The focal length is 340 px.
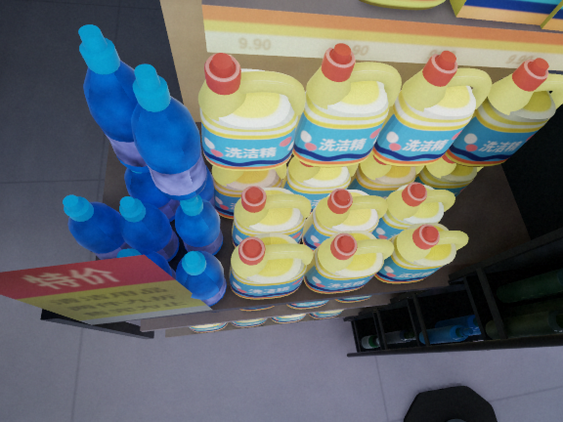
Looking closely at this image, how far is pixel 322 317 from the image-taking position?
4.425 feet

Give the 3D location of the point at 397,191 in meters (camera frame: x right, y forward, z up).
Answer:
(0.230, 0.653, 0.037)

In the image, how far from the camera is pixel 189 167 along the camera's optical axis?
0.46 m

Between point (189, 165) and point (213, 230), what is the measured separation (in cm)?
18.6

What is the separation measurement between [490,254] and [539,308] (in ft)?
0.75

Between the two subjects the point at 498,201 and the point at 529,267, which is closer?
the point at 529,267

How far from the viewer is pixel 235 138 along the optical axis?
1.577ft

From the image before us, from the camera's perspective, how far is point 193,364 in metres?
1.47

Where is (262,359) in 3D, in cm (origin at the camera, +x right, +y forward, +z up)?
(-8.0, 150.2, -65.5)

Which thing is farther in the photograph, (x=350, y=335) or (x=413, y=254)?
(x=350, y=335)

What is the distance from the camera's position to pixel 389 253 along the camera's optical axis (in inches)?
23.41

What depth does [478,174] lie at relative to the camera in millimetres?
891

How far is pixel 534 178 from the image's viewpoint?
808mm

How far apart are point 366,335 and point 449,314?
0.58 m

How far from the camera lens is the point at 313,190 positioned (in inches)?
27.07

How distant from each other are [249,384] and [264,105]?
1.35 m

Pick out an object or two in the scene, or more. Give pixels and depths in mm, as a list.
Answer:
- yellow jug [245,108]: 439 mm
- blue bottle [194,234]: 600 mm

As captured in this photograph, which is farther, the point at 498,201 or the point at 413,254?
the point at 498,201
